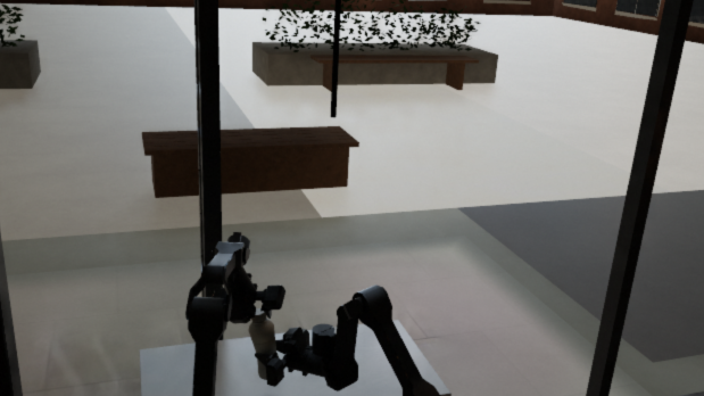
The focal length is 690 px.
range to the bottle @ (264,344): 1.8 metres
range to the spot at (334,335): 1.7 metres
range to the spot at (164,389): 1.8 metres
range to the spot at (654,129): 2.3 metres
range to the spot at (597,355): 2.7 metres
range to the spot at (624,278): 2.5 metres
estimated depth of the spot at (303,393): 1.8 metres
